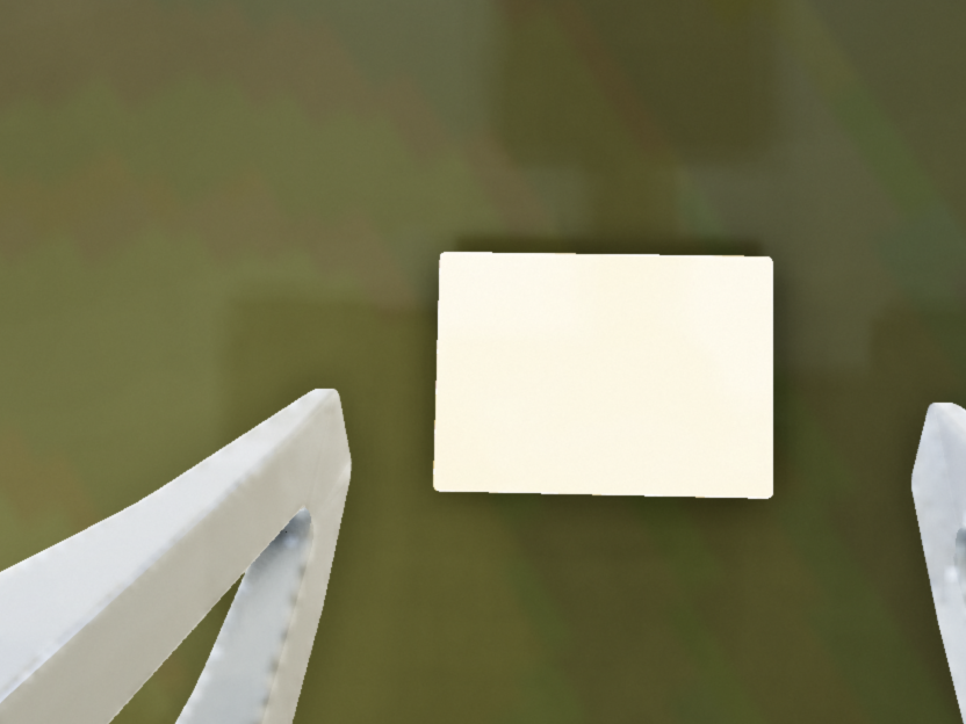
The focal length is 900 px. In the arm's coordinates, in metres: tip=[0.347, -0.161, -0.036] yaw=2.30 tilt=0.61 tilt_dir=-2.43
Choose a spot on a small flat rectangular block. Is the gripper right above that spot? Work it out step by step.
Small flat rectangular block: pixel (581, 419)
Where the gripper would land: (627, 420)
Gap right in the picture: about -0.006 m
Gap up in the picture: about 0.000 m
Picture right, in the arm's axes = (cos(yaw), sin(yaw)) = (cos(2.30), sin(2.30)) = (-0.666, 0.746)
Picture up, in the arm's axes = (-sin(yaw), cos(yaw)) = (-0.746, -0.666)
Move = gap right * picture right + gap up * picture up = -0.006 * (-0.666, 0.746) + 0.000 * (-0.746, -0.666) = (0.004, -0.004) m
New position = tip + move = (0.347, -0.161) + (0.004, -0.004) = (0.351, -0.165) m
Length of the move = sqrt(0.004^2 + (-0.004)^2) = 0.006 m
Lined up (within 0.02 m)? 0.006 < 0.02, so yes
